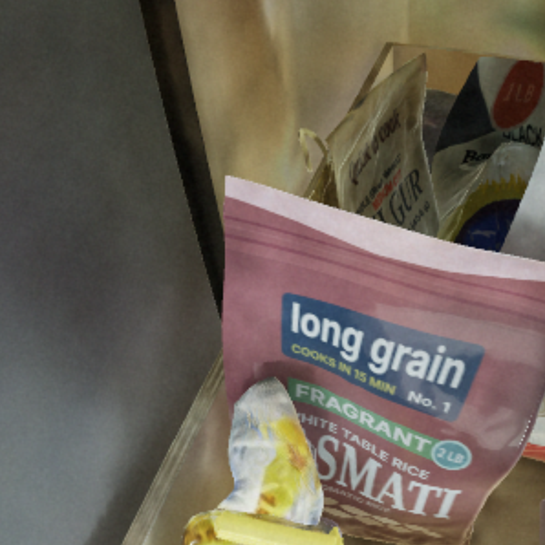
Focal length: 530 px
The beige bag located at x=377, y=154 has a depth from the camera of 323 mm.
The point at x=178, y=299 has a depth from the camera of 279 mm.
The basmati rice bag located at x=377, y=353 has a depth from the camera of 208 mm.
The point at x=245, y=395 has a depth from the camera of 233 mm.
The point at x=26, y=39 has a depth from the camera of 150 mm.
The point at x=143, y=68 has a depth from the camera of 211 mm.
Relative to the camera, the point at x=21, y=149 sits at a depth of 161 mm.
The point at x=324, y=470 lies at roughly 254 mm from the camera.
